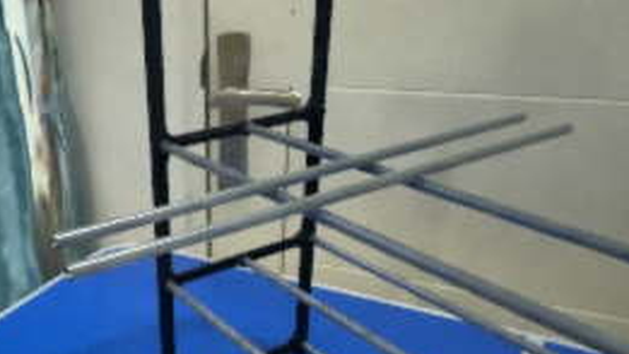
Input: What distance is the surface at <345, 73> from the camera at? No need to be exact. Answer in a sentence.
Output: Looking through the camera, the surface at <345, 73> is about 90 centimeters away.
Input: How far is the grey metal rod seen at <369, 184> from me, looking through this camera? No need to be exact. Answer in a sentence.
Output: In this image, the depth of the grey metal rod seen at <369, 184> is roughly 41 centimeters.
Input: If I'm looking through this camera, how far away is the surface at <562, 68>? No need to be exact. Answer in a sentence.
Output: The camera is separated from the surface at <562, 68> by 84 centimeters.
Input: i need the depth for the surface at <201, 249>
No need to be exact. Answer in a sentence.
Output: The surface at <201, 249> lies at roughly 104 centimeters from the camera.
